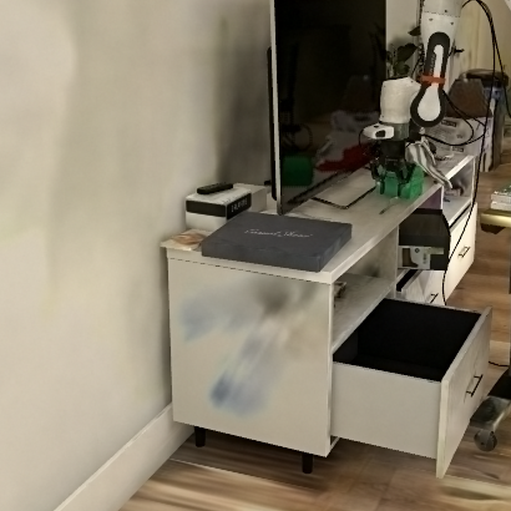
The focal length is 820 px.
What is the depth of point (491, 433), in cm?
229.5
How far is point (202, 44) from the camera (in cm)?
220.8
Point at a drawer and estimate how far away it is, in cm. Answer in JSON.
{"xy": [424, 391], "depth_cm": 194.7}
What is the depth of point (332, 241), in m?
2.03
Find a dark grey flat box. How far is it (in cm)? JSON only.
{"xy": [269, 248], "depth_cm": 196.8}
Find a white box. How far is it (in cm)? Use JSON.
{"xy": [207, 218], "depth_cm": 217.2}
